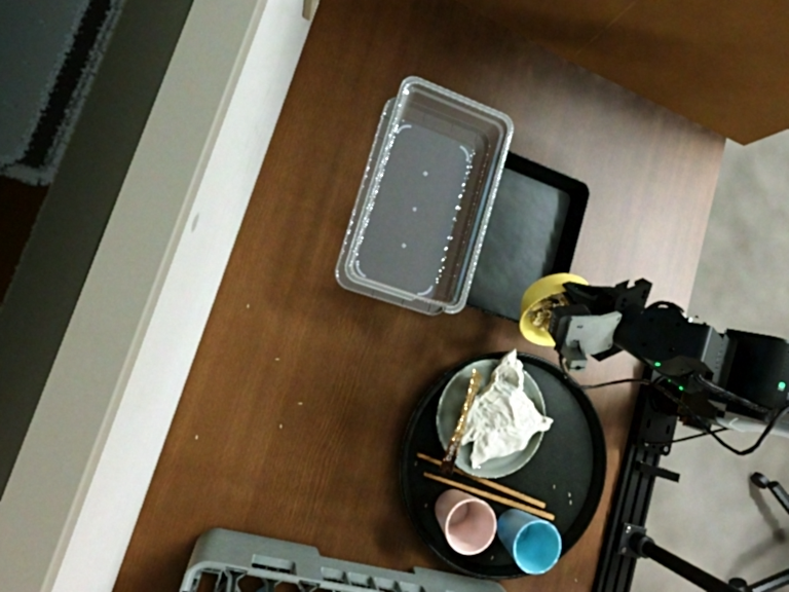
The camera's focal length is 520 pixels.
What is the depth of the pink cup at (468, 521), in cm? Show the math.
Real span ≈ 9.7 cm
Edge pixels: (452, 489), (482, 549)
Span in pixels = √((482 - 452)² + (549 - 489)²) = 67 px
Depth = focal length · real span / span in pixels = 520 · 9.7 / 67 = 75.3 cm
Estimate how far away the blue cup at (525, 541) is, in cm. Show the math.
Real span ≈ 7.2 cm
Edge pixels: (511, 555), (546, 521)
Span in pixels = √((546 - 511)² + (555 - 521)²) = 49 px
Depth = focal length · real span / span in pixels = 520 · 7.2 / 49 = 76.4 cm
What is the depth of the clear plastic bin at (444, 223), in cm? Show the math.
Real span ≈ 31.2 cm
Edge pixels: (400, 297), (463, 96)
Span in pixels = √((463 - 400)² + (297 - 96)²) = 211 px
Depth = focal length · real span / span in pixels = 520 · 31.2 / 211 = 76.9 cm
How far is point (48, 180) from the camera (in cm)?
27.5
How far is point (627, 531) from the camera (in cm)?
87.8
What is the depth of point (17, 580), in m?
0.352
